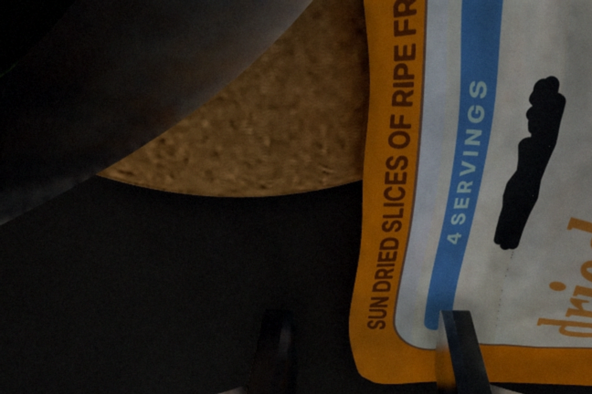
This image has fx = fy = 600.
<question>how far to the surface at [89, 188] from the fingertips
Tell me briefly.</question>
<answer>Looks like 7.9 centimeters.</answer>
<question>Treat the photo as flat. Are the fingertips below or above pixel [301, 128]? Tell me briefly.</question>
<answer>The fingertips appear below pixel [301, 128] in the photo.</answer>
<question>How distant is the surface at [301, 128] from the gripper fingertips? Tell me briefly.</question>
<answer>Looks like 5.7 centimeters.</answer>
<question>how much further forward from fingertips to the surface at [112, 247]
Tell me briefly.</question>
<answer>Something like 1.6 centimeters.</answer>
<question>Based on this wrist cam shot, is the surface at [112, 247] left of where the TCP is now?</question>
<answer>yes</answer>
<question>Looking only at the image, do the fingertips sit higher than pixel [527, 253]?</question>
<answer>No.</answer>
